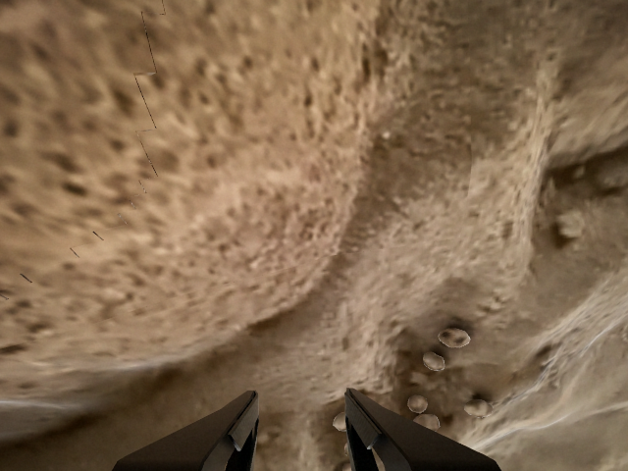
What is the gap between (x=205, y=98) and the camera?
13.6 centimetres

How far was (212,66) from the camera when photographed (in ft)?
0.438

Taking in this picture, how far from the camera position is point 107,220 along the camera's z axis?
0.136 metres

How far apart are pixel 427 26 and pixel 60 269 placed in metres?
0.242

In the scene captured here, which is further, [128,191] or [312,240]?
[312,240]

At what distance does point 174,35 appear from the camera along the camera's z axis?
12.0 cm

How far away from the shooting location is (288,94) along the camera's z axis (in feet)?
0.525

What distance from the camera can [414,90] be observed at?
20.6 centimetres

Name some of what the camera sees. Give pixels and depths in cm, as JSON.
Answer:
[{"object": "small clod", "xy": [459, 340], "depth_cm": 28.4}, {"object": "rough brown mound", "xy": [0, 114], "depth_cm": 9.7}]

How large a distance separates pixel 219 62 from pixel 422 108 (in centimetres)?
13.4

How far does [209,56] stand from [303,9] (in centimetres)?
5.4

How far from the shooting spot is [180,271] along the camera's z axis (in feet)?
0.599

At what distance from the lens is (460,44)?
0.200m

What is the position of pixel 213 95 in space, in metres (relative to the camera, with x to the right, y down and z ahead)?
(-0.044, -0.062, 0.138)

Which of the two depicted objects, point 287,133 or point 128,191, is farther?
point 287,133

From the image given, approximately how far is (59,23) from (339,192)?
155mm

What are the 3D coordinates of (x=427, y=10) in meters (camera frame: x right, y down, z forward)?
(0.068, -0.136, 0.195)

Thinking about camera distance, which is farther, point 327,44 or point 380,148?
point 380,148
